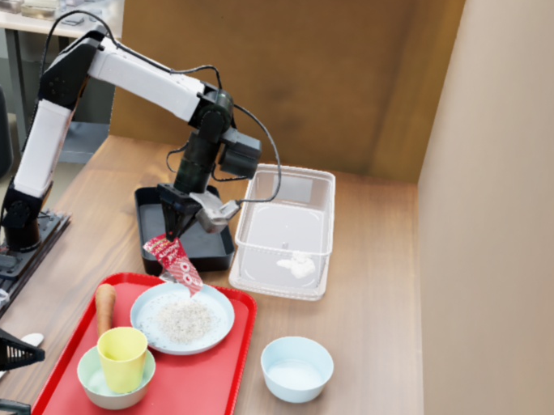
Judging from the image, how far is the red wrapper at [164, 247] from the yellow cup at [129, 362]? [metres] Leave out the unit.
=> 0.25
Measured from the camera, is the yellow cup at [129, 362] farther than the red wrapper at [164, 247]? Write 1 for yes and 0 for no.
=> 0
Looking at this photo, is the clear plastic bin at [301, 229] or the pale blue plate at [215, 302] farther from where the picture was taken?
=> clear plastic bin
